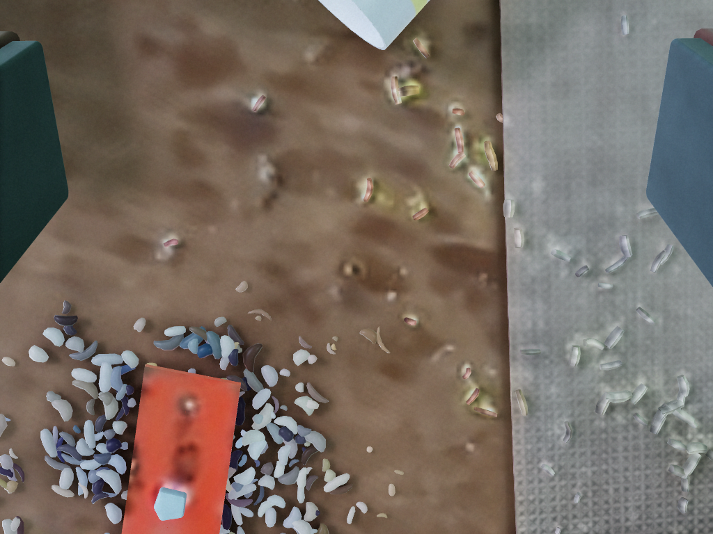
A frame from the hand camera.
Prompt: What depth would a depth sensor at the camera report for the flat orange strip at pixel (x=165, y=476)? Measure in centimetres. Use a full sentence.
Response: The distance between the lens and the flat orange strip at pixel (x=165, y=476) is 29.0 centimeters.

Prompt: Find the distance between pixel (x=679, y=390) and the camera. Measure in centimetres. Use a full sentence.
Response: The depth of pixel (x=679, y=390) is 30.6 centimeters.

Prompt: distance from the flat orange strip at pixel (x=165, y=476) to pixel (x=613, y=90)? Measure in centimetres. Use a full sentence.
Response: The actual distance between the flat orange strip at pixel (x=165, y=476) and pixel (x=613, y=90) is close to 20.3 centimeters.

